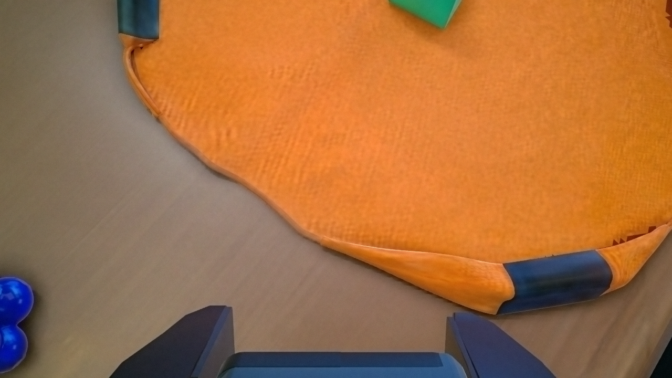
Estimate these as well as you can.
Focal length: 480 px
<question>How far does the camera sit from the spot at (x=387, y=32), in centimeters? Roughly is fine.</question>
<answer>23 cm.</answer>
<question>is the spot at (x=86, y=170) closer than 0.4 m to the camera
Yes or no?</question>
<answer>Yes.</answer>
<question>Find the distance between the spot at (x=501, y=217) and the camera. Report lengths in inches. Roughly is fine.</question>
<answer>8 in.</answer>
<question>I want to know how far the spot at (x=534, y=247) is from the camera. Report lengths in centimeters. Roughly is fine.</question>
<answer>20 cm.</answer>
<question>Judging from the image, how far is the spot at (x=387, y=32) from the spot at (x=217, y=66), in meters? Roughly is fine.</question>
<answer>0.08 m.</answer>
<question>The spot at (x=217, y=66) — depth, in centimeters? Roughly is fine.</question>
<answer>22 cm.</answer>
